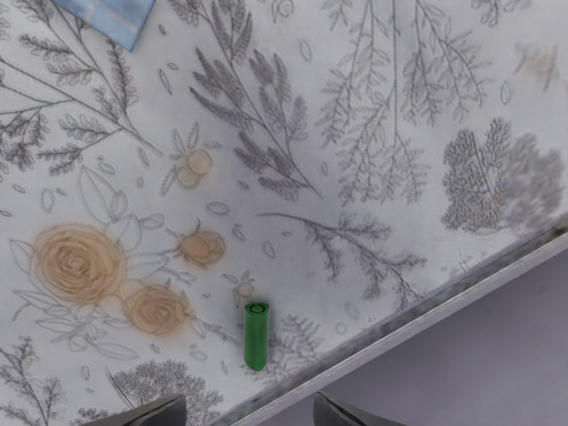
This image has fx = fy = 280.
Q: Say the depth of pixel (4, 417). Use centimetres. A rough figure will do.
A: 13
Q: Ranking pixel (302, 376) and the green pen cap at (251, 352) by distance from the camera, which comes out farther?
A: pixel (302, 376)
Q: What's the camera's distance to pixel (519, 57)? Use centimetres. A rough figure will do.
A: 13
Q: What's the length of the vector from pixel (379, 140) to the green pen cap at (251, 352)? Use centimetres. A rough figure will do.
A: 11
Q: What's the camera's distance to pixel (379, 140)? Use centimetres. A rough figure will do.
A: 13
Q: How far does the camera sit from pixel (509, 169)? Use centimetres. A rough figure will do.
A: 14
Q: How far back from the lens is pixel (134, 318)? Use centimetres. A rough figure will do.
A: 13
